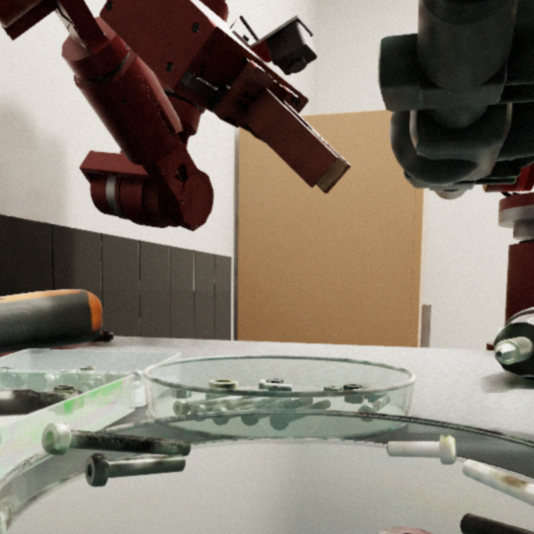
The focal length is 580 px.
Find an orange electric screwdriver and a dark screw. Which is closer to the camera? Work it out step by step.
Orange electric screwdriver: pixel (64, 323), depth ≈ 32.5 cm
Dark screw: pixel (95, 467), depth ≈ 9.0 cm
Depths: 9.0 < 32.5
Closer to the camera: dark screw
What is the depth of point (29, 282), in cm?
72.2
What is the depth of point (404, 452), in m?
0.109
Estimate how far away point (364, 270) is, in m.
1.389
